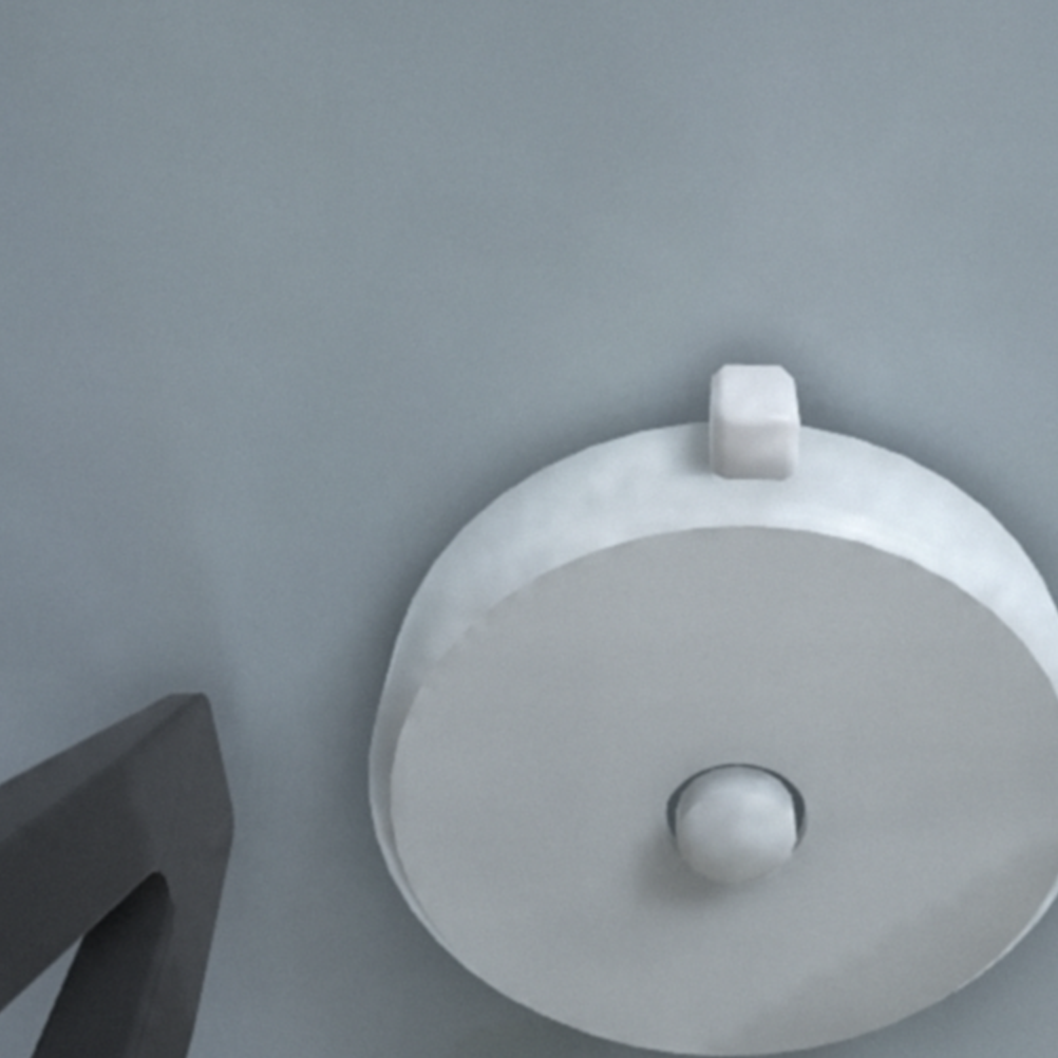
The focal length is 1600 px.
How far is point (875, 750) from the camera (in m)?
0.121
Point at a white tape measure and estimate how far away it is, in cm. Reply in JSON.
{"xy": [750, 569], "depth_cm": 11.2}
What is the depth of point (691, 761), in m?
0.121
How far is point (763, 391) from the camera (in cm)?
11.2
